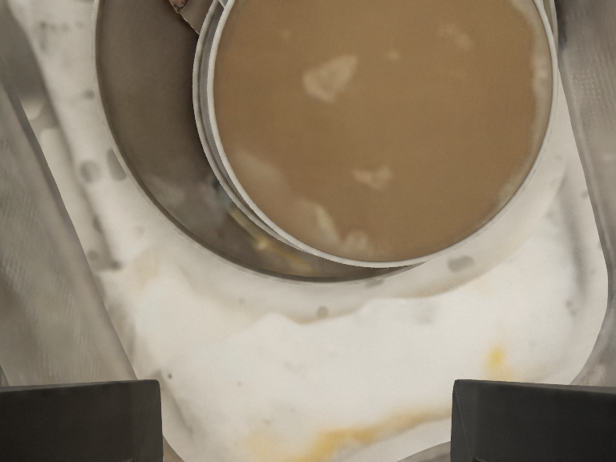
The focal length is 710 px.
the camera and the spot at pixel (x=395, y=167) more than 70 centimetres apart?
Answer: No
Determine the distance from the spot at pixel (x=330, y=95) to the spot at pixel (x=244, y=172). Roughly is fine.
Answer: 6 centimetres
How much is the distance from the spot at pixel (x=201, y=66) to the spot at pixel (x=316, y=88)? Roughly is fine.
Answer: 7 centimetres
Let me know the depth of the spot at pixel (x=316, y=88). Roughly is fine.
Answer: 34 centimetres
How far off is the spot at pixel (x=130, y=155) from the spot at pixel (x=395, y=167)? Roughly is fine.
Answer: 15 centimetres
